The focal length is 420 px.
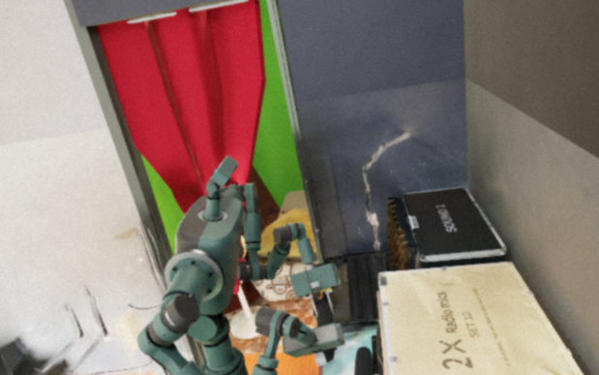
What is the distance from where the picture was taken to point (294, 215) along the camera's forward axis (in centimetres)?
314.9

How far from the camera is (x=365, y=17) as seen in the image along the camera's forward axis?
1547 millimetres

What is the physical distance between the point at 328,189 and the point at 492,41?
853mm

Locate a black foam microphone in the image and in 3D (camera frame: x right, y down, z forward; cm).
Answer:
(361, 361), at (18.2, 51.3, 125.2)

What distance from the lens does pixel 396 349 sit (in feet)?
3.328

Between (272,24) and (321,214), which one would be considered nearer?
(272,24)

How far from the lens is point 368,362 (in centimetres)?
125.0

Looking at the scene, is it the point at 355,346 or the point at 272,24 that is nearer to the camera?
the point at 355,346

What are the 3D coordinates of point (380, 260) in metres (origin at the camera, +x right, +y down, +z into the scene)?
(0.332, 0.297, 1.736)

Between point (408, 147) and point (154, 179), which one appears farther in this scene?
point (154, 179)

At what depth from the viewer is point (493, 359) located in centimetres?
93.7

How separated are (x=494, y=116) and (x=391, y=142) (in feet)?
1.575

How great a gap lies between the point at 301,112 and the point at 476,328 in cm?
102.4

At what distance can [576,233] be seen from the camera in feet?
2.827

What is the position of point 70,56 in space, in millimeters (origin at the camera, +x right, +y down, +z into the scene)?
(-959, -546, 1782)

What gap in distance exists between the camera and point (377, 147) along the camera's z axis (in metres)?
1.732

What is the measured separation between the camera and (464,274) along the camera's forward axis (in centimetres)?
123.1

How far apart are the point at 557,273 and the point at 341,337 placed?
0.545 m
